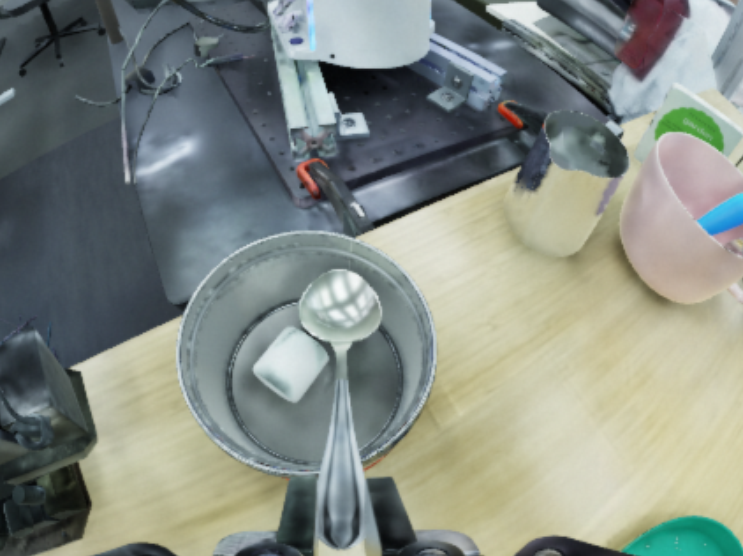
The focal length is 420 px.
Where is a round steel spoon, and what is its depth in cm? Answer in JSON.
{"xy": [330, 308], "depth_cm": 20.9}
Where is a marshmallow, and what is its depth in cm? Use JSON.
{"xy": [280, 361], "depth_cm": 20.1}
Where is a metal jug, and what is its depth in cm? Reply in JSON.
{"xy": [583, 150], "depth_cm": 27.9}
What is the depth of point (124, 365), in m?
0.255
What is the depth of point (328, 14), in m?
0.345
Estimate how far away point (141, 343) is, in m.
0.264
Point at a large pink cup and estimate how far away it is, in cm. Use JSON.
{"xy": [668, 261], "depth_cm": 23.2}
